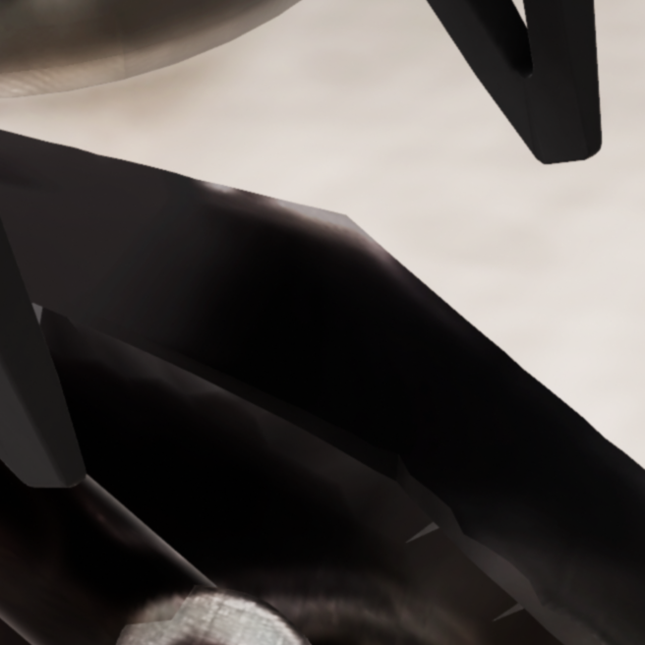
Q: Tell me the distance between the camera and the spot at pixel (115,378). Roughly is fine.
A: 77 centimetres
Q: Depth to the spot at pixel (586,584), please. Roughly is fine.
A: 71 centimetres
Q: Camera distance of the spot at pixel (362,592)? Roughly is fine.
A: 76 centimetres
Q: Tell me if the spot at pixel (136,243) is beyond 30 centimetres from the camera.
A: yes
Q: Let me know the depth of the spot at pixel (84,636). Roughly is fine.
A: 68 centimetres
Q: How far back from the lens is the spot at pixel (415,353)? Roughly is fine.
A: 73 centimetres
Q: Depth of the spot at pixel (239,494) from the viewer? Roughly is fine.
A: 76 centimetres
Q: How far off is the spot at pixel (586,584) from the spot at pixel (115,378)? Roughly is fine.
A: 11 centimetres
